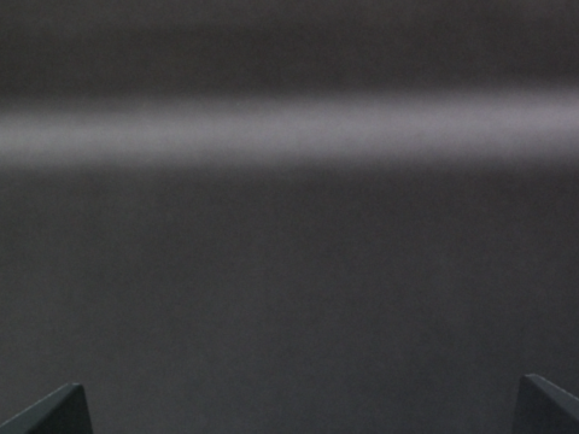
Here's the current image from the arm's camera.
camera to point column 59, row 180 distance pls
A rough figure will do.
72 cm from the camera.
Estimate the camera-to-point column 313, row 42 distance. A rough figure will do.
About 82 cm.
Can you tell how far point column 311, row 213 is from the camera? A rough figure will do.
That's 67 cm.
